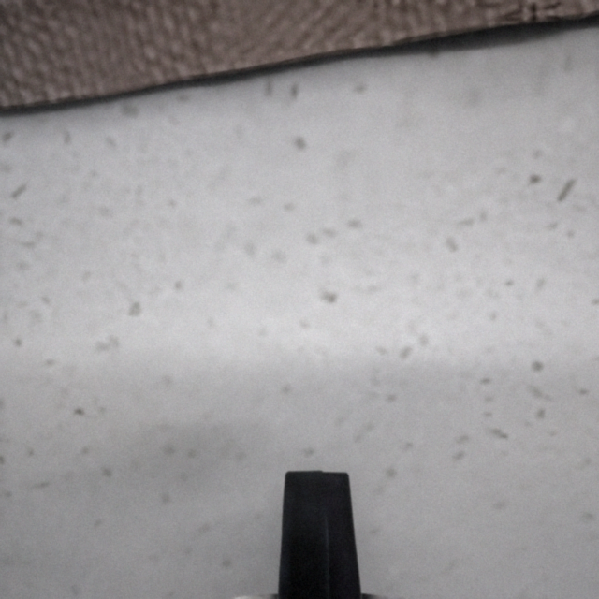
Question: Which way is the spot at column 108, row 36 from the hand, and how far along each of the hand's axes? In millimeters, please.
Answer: 39 millimeters left, 79 millimeters up, 41 millimeters forward

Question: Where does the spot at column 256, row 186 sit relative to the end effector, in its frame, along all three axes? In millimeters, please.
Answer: 12 millimeters left, 50 millimeters up, 41 millimeters forward

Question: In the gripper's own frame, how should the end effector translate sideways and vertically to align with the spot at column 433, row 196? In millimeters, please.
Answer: 24 millimeters right, 49 millimeters up

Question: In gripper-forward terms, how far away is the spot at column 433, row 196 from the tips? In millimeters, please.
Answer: 36 millimeters

